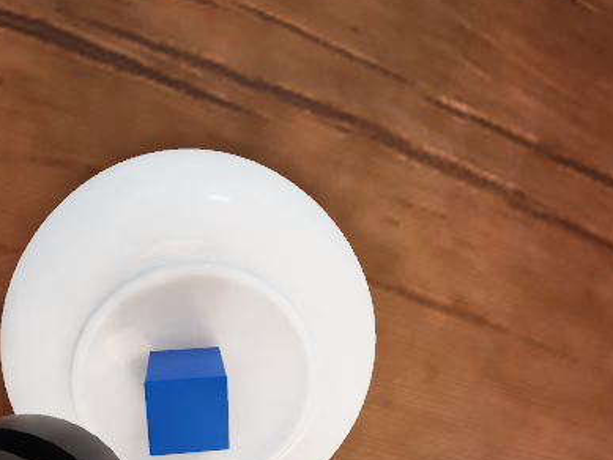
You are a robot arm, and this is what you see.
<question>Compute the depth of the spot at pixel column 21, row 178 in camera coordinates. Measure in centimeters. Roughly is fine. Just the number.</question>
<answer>14</answer>
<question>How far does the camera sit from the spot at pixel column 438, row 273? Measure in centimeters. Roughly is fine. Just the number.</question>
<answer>19</answer>
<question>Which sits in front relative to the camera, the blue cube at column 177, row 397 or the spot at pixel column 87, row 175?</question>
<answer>blue cube at column 177, row 397</answer>
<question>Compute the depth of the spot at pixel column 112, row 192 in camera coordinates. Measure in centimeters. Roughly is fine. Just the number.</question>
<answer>11</answer>
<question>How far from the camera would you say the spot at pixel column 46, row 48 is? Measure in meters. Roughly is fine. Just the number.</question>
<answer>0.14</answer>
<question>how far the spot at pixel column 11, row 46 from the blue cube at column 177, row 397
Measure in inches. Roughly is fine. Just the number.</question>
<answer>5</answer>
